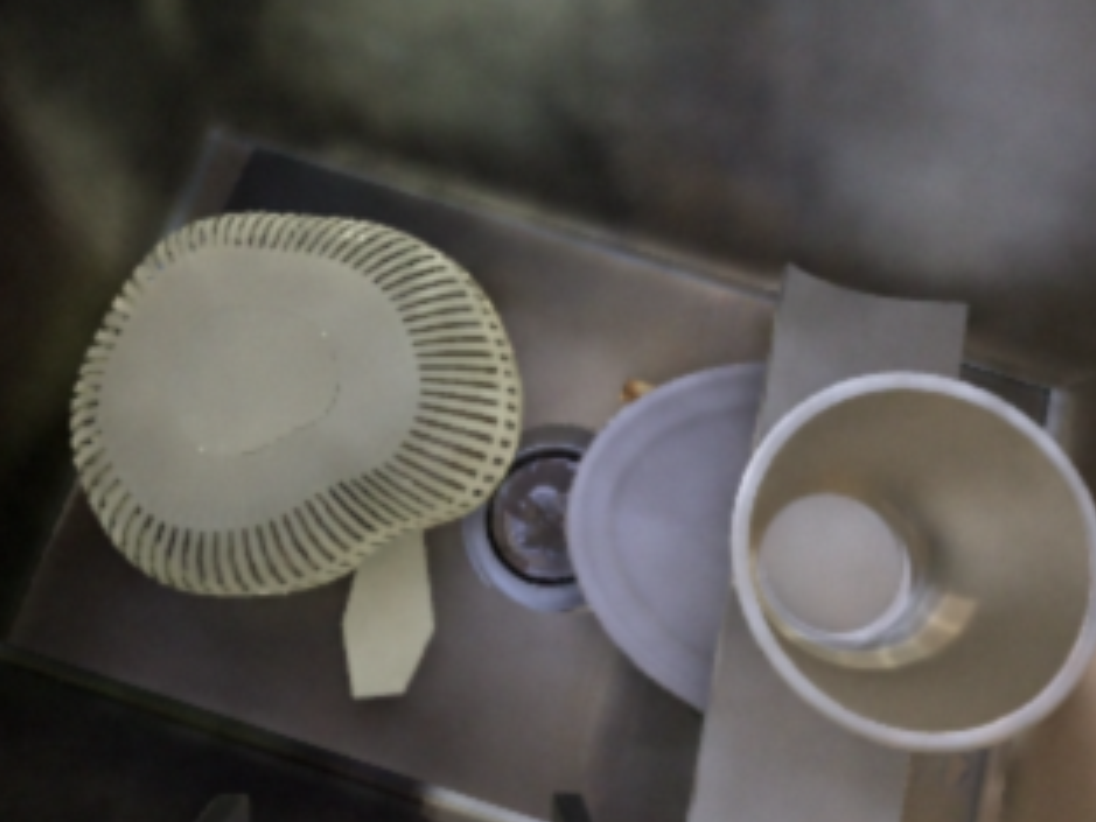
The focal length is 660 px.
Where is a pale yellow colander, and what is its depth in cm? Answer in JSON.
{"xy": [281, 421], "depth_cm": 26.2}
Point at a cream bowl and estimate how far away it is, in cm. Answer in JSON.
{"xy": [947, 599], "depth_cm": 31.7}
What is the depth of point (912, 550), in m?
0.329
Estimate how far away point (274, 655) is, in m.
0.370
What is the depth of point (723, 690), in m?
0.318
